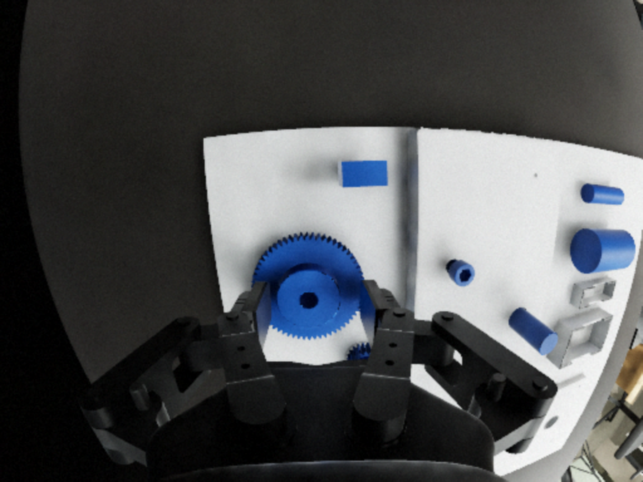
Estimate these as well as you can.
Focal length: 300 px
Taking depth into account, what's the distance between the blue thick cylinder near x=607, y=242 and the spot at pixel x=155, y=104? 310 millimeters
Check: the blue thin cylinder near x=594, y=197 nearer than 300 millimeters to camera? yes
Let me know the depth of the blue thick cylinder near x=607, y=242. 148 millimeters
